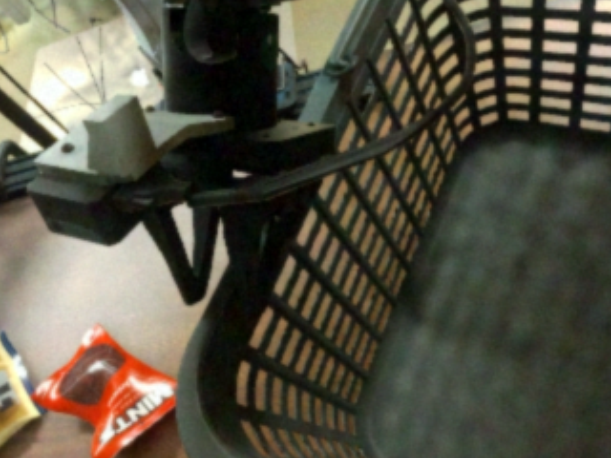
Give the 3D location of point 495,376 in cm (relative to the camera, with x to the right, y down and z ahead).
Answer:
(16.0, 12.5, 51.9)

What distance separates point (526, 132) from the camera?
60.3 cm

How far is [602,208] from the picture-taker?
1.810 feet

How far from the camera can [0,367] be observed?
0.70 meters

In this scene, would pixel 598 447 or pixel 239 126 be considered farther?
pixel 598 447

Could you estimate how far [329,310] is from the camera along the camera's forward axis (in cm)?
45.0

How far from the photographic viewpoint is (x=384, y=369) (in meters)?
0.55

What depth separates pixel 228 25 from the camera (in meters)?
0.20

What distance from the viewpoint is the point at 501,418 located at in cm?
50.3

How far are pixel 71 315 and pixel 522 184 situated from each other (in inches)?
21.26

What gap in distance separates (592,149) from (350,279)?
26.3cm

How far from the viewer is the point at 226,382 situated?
13.71 inches

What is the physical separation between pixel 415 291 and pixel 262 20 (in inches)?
14.20

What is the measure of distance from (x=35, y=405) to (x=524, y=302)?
0.54m

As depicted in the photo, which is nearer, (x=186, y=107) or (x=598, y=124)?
(x=186, y=107)

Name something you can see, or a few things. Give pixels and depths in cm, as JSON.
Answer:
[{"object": "grey plastic basket", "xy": [510, 426], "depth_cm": 49.9}]

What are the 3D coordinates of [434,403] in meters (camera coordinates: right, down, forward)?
(0.110, 0.150, 0.525)

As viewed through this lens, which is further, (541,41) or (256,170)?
(541,41)
